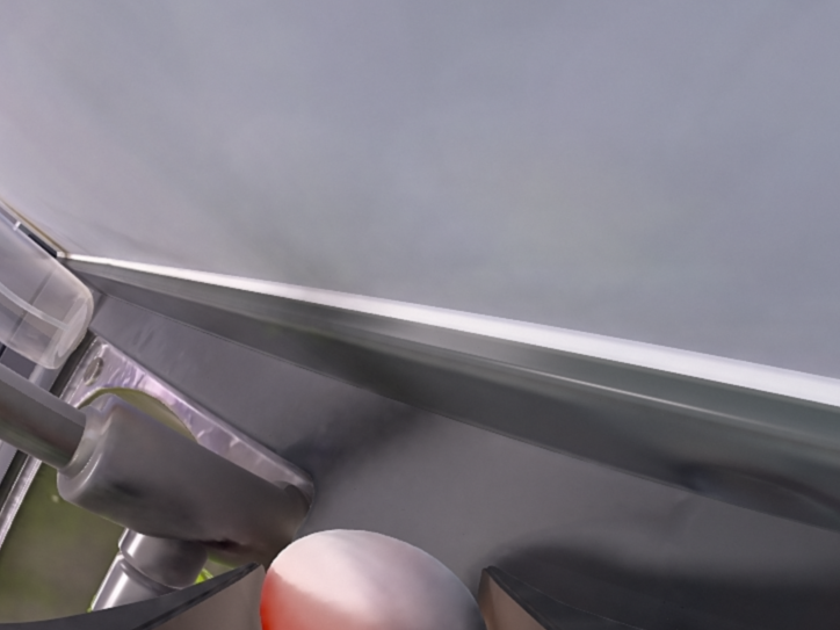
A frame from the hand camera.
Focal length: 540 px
The sideways correction needed to align the end effector with the steel tap spout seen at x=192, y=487 is 7.0 centimetres to the left.
Looking down the gripper's axis, the fingertips are behind the steel tap spout by 6.3 centimetres.
